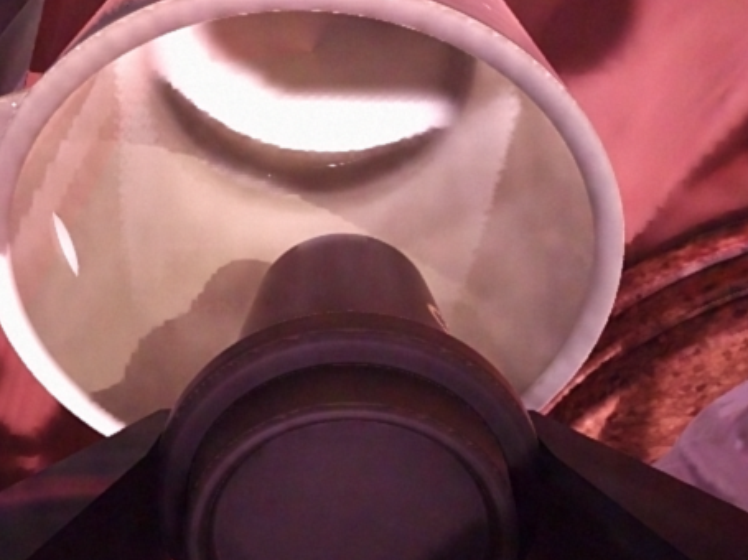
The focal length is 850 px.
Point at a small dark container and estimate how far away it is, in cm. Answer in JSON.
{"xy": [340, 399], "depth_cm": 6.8}
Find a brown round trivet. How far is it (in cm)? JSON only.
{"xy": [643, 284], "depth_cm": 20.1}
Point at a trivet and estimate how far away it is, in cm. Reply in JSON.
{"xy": [737, 280], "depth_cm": 18.7}
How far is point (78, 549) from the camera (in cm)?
6.0
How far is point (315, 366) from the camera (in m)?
0.07
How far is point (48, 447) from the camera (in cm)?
24.8
